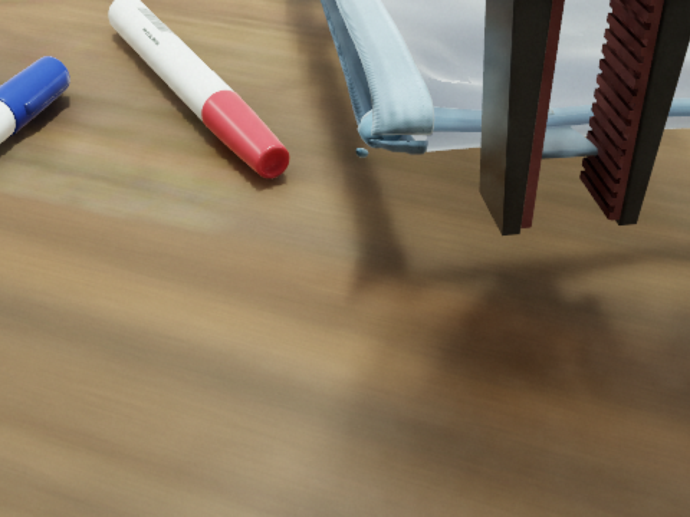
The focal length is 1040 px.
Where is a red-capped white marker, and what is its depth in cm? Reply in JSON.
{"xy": [158, 42], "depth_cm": 40.6}
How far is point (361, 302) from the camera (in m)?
0.29
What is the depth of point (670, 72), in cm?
24.2
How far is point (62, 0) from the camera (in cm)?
48.3
